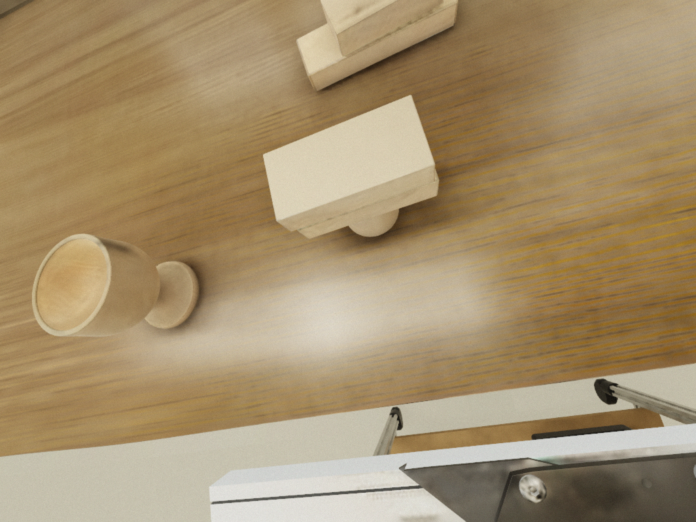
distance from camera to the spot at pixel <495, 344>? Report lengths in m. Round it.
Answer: 0.14
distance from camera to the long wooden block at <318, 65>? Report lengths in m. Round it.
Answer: 0.18
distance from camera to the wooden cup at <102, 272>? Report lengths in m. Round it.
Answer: 0.16
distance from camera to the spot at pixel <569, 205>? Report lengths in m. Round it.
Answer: 0.14
